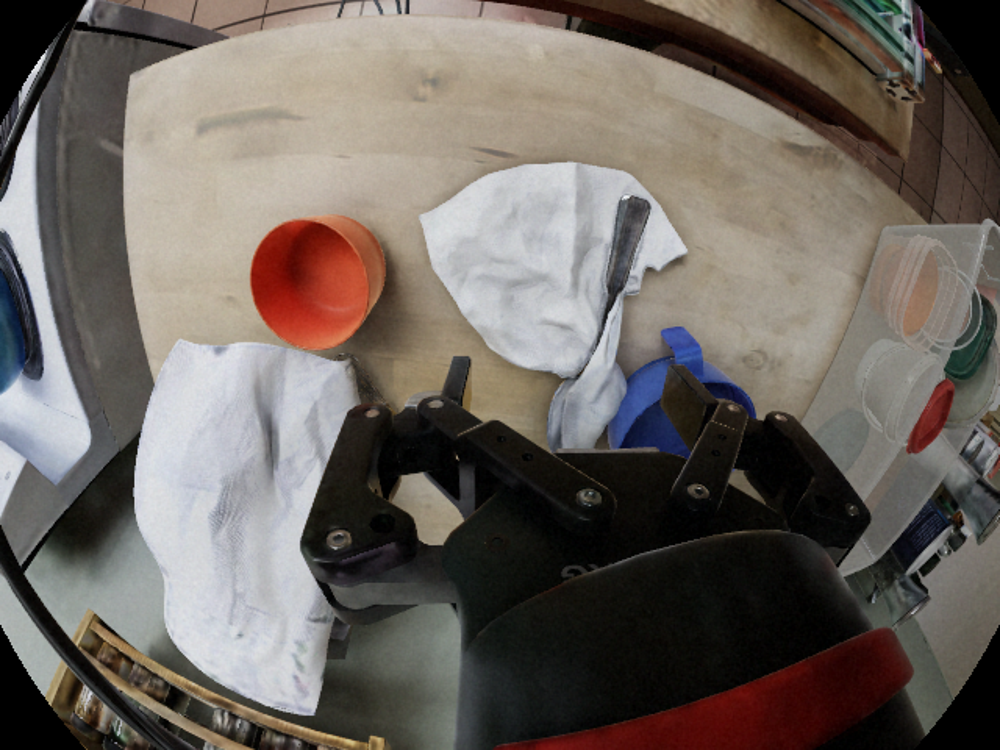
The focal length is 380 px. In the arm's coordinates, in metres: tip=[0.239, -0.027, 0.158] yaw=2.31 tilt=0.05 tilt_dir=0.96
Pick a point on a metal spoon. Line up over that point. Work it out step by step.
Metal spoon: at (636, 211)
Spot straight below the gripper: (549, 313)
Offset right in the picture ≈ 0.048 m
Offset up in the picture ≈ 0.069 m
Picture right, in the arm's axes = (cos(yaw), sin(yaw)) = (cos(2.31), sin(2.31)) = (-0.674, 0.739)
Picture up, in the arm's axes = (-sin(yaw), cos(yaw)) = (-0.739, -0.674)
Move = offset right * picture right + offset up * picture up = 0.048 * (-0.674, 0.739) + 0.069 * (-0.739, -0.674) = (-0.083, -0.011) m
Target = tip + move = (0.239, -0.027) + (-0.083, -0.011) = (0.156, -0.038) m
Length of the move = sqrt((-0.083)^2 + (-0.011)^2) = 0.084 m
Lined up before moving (within 0.02 m)? 0.084 >= 0.02, so no
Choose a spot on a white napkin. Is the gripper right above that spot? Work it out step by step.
White napkin: at (558, 235)
Spot straight below the gripper: (549, 313)
Offset right in the picture ≈ 0.001 m
Offset up in the picture ≈ 0.050 m
Picture right, in the arm's axes = (cos(yaw), sin(yaw)) = (cos(2.31), sin(2.31)) = (-0.674, 0.739)
Picture up, in the arm's axes = (-sin(yaw), cos(yaw)) = (-0.739, -0.674)
Move = offset right * picture right + offset up * picture up = 0.001 * (-0.674, 0.739) + 0.050 * (-0.739, -0.674) = (-0.038, -0.033) m
Target = tip + move = (0.239, -0.027) + (-0.038, -0.033) = (0.201, -0.060) m
Length of the move = sqrt((-0.038)^2 + (-0.033)^2) = 0.050 m
Lined up (within 0.02 m)? 0.050 >= 0.02, so no
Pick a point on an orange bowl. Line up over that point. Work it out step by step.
Orange bowl: at (302, 282)
Spot straight below the gripper: (549, 313)
Offset right in the picture ≈ -0.160 m
Offset up in the picture ≈ 0.021 m
Picture right, in the arm's axes = (cos(yaw), sin(yaw)) = (cos(2.31), sin(2.31)) = (-0.674, 0.739)
Picture up, in the arm's axes = (-sin(yaw), cos(yaw)) = (-0.739, -0.674)
Move = offset right * picture right + offset up * picture up = -0.160 * (-0.674, 0.739) + 0.021 * (-0.739, -0.674) = (0.092, -0.132) m
Target = tip + move = (0.239, -0.027) + (0.092, -0.132) = (0.331, -0.159) m
Length of the move = sqrt(0.092^2 + (-0.132)^2) = 0.161 m
Lined up before moving (within 0.02 m)? 0.161 >= 0.02, so no
